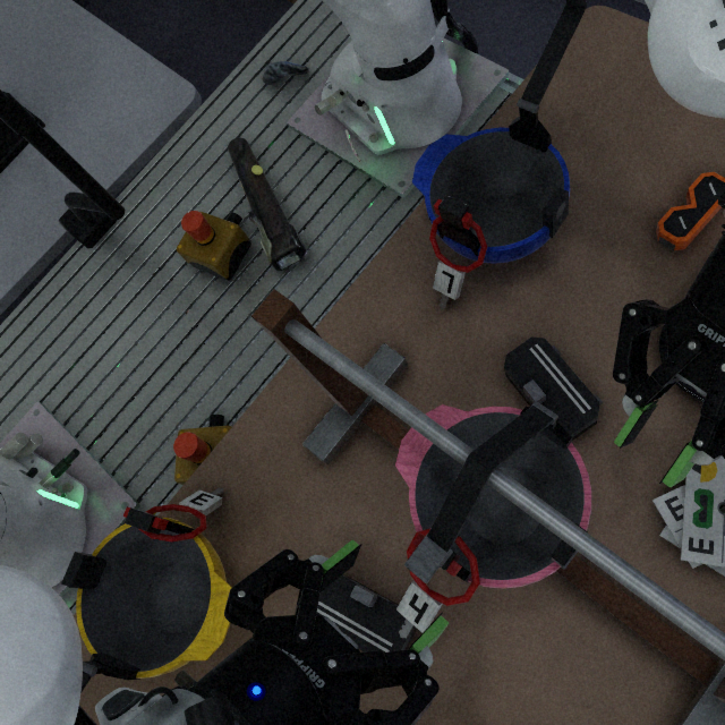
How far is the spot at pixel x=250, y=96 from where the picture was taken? ~48.1 inches
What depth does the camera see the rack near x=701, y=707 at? ~25.9 inches
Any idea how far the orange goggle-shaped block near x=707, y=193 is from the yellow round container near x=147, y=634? ~30.9 inches
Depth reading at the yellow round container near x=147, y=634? ~31.9 inches
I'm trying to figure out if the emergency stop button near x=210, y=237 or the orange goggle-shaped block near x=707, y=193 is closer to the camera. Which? the orange goggle-shaped block
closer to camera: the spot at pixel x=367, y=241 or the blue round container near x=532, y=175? the blue round container near x=532, y=175
